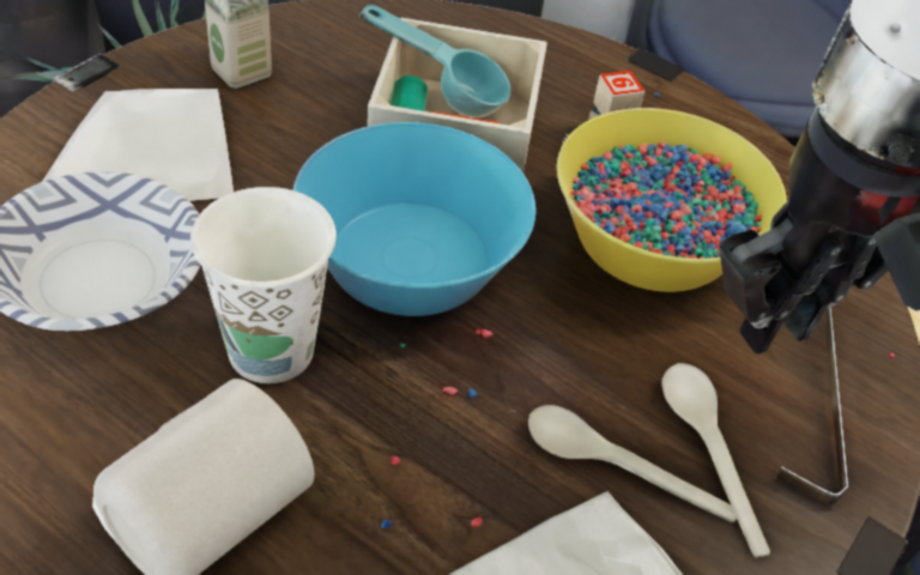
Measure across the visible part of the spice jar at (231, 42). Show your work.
True size ≈ 5.6 cm
Edge pixels: (208, 44), (270, 41)
Apparent size = sqrt((270 - 208)^2 + (44 - 41)^2) = 62 px
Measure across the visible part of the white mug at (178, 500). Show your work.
True size ≈ 12.3 cm
Edge pixels: (118, 546), (289, 418)
Apparent size = sqrt((289 - 118)^2 + (546 - 418)^2) = 214 px
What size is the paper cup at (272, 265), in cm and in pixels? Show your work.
True size ≈ 12.8 cm
Edge pixels: (247, 189), (306, 366)
Apparent size = sqrt((306 - 247)^2 + (366 - 189)^2) = 187 px
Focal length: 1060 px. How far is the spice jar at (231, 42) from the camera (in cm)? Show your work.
Distance from the camera = focal length * true size / apparent size = 1060 * 5.6 / 62 = 95.7 cm
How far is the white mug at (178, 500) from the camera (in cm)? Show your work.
Distance from the camera = focal length * true size / apparent size = 1060 * 12.3 / 214 = 60.9 cm
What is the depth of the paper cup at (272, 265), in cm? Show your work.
Distance from the camera = focal length * true size / apparent size = 1060 * 12.8 / 187 = 72.6 cm
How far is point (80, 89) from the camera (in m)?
0.923
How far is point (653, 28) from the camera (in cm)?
219.4
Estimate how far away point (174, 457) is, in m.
0.585
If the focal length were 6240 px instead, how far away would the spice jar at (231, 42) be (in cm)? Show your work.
Distance from the camera = focal length * true size / apparent size = 6240 * 5.6 / 62 = 563.6 cm
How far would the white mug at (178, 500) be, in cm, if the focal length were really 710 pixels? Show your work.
Distance from the camera = focal length * true size / apparent size = 710 * 12.3 / 214 = 40.8 cm
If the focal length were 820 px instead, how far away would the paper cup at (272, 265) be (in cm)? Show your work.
Distance from the camera = focal length * true size / apparent size = 820 * 12.8 / 187 = 56.1 cm
